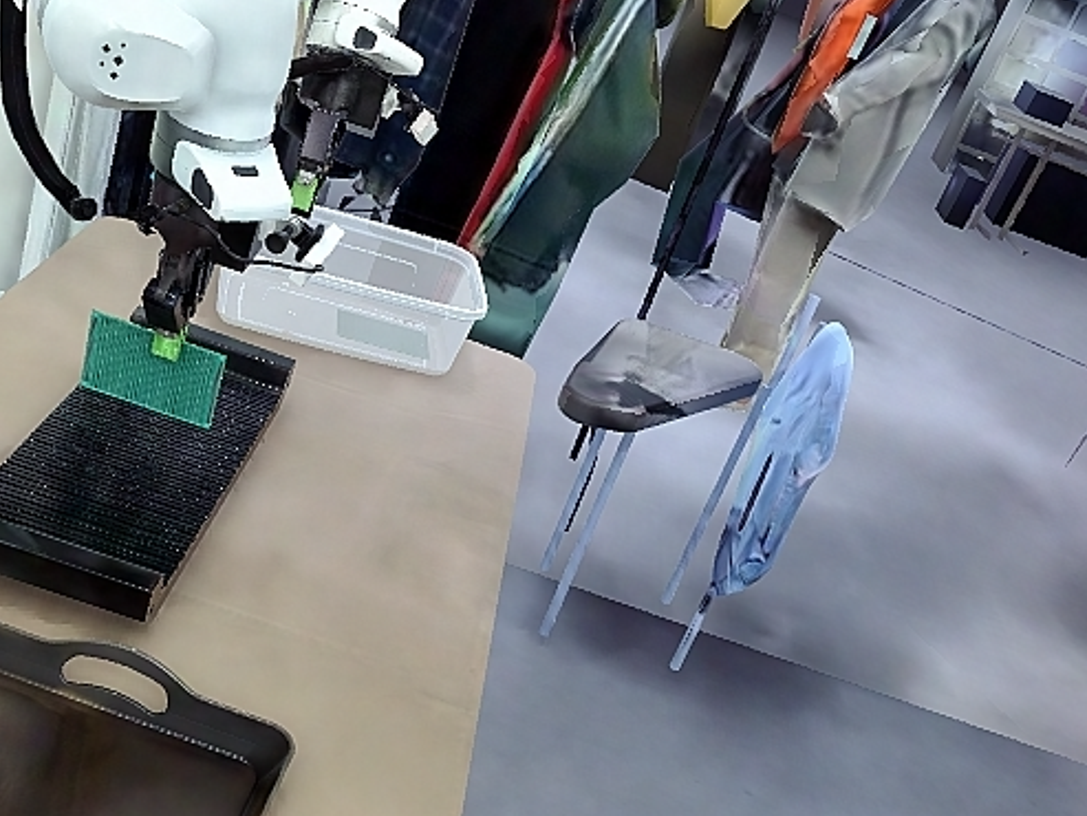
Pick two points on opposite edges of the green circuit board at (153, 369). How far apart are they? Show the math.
True size ≈ 12.0 cm
Edges: (86, 346), (218, 392)
Size in pixels = √((218 − 86)² + (392 − 346)²) = 140 px
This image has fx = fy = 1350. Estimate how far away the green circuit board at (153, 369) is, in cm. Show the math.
Distance = focal length × true size / size in pixels = 1350 × 12.0 / 140 = 115.7 cm
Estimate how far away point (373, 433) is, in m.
1.491
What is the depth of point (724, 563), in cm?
276.9
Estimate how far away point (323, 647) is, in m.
1.140
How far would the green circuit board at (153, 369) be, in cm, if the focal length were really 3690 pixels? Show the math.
Distance = focal length × true size / size in pixels = 3690 × 12.0 / 140 = 316.3 cm
